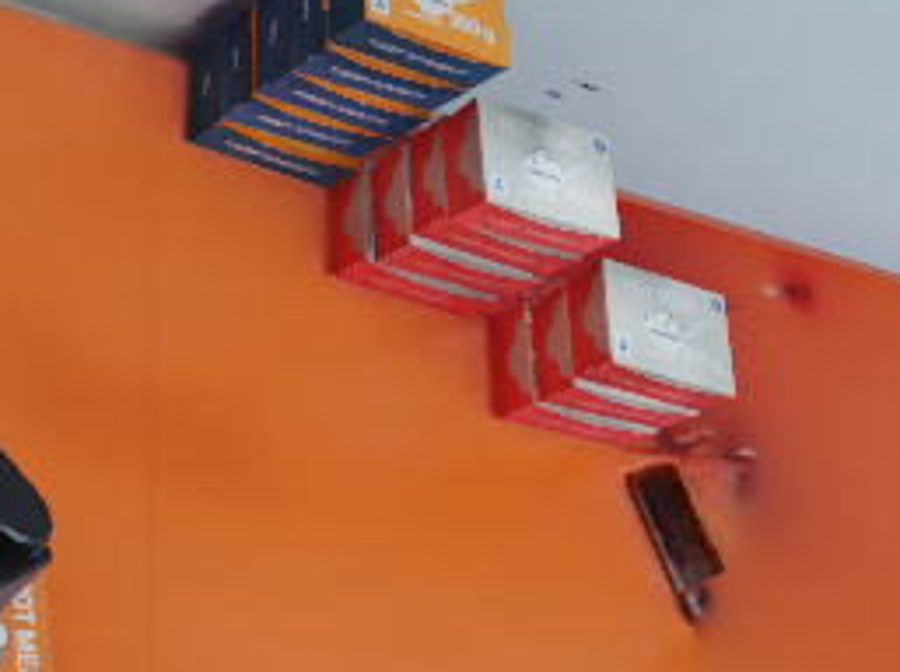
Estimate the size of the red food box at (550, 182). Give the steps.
Actual size ≈ 18.5 cm
Edges: (441, 151), (615, 201)
Size in pixels = sqrt((615 - 441)^2 + (201 - 151)^2) = 181 px
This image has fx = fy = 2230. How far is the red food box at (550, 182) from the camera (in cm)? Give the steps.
Distance = focal length * actual size / size in pixels = 2230 * 18.5 / 181 = 227.9 cm
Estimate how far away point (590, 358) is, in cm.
224.6
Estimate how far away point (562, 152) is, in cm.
221.8
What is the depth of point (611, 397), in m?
2.290
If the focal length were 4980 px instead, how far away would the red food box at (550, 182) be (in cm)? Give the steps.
Distance = focal length * actual size / size in pixels = 4980 * 18.5 / 181 = 509.0 cm
